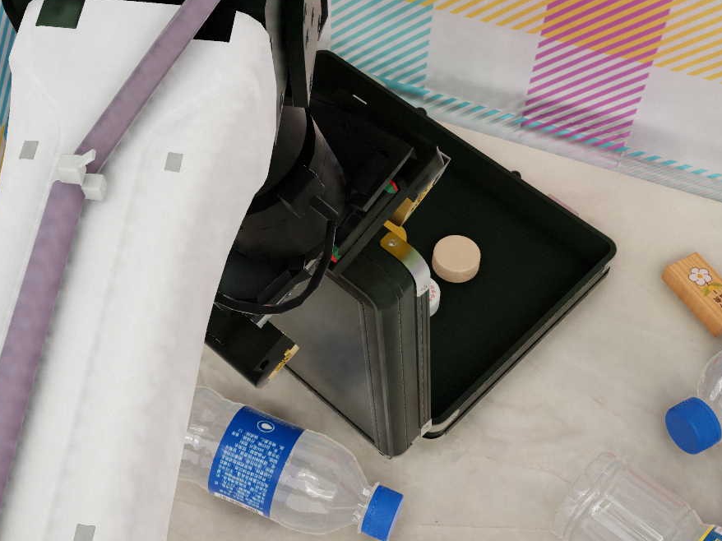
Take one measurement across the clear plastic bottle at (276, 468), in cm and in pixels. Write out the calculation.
Actual size ~ 5.7 cm
Opposite edges: (258, 513), (295, 424)
Apparent size = sqrt((295 - 258)**2 + (513 - 424)**2) = 96 px
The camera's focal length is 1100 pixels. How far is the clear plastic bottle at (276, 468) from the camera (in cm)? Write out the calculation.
Distance = focal length * actual size / apparent size = 1100 * 5.7 / 96 = 65.3 cm
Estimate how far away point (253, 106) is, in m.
0.273
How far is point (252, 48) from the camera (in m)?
0.269
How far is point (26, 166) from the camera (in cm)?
24.9
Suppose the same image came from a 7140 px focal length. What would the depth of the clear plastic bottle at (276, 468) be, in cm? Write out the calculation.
Distance = focal length * actual size / apparent size = 7140 * 5.7 / 96 = 423.9 cm
